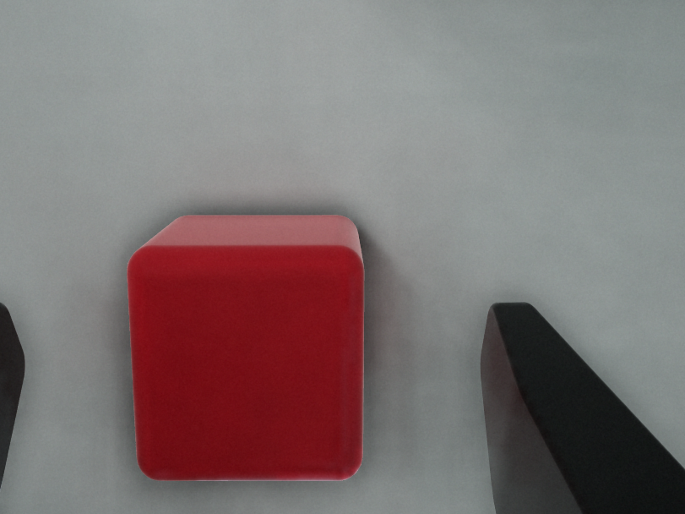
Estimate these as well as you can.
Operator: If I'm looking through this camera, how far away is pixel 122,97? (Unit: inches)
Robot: 4.1 inches
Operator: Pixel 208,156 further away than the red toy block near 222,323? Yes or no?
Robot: Yes
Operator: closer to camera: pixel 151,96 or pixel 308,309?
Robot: Pixel 308,309
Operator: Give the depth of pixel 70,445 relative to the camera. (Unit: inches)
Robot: 4.4 inches
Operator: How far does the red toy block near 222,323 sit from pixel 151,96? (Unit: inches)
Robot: 1.5 inches
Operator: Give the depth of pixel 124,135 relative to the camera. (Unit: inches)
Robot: 4.1 inches
